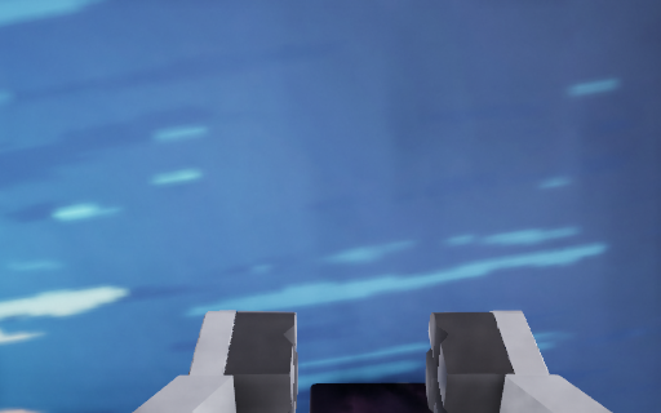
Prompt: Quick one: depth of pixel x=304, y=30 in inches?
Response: 4.8 in.

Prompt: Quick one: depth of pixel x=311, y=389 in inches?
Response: 6.2 in.

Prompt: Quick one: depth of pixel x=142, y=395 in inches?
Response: 6.4 in.

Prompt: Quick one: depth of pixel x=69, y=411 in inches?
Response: 6.5 in.

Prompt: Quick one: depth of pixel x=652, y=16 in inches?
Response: 4.8 in.

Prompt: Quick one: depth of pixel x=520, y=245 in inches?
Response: 5.6 in.

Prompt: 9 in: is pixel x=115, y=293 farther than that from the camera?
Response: No.

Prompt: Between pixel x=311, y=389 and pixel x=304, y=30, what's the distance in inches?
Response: 3.3 in.

